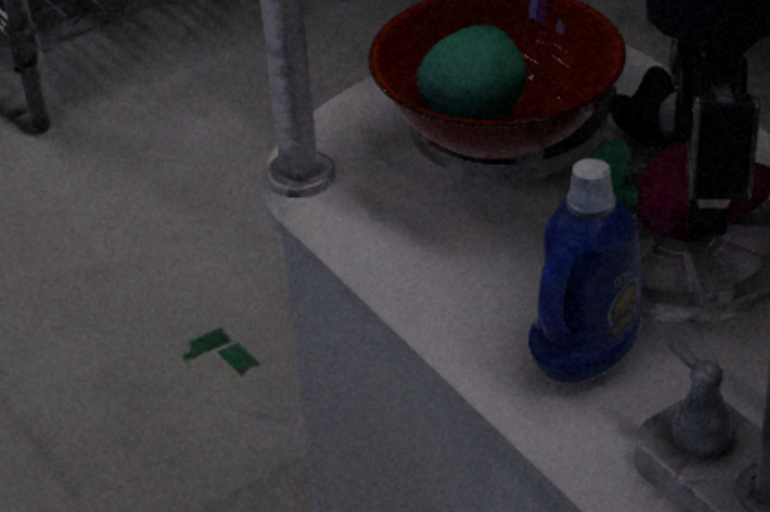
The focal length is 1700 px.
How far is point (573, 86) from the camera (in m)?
1.090
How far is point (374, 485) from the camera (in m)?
1.107
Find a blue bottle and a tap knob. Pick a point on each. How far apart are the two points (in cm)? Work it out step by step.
Blue bottle: pixel (602, 304), depth ≈ 89.3 cm
Tap knob: pixel (695, 410), depth ≈ 84.0 cm
Gap across the image ≈ 6.1 cm
Depth gap = 89.3 - 84.0 = 5.3 cm
Distance = sqrt(gap across the image^2 + depth gap^2) = sqrt(6.1^2 + 5.3^2) = 8.1 cm
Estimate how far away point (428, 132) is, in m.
1.030
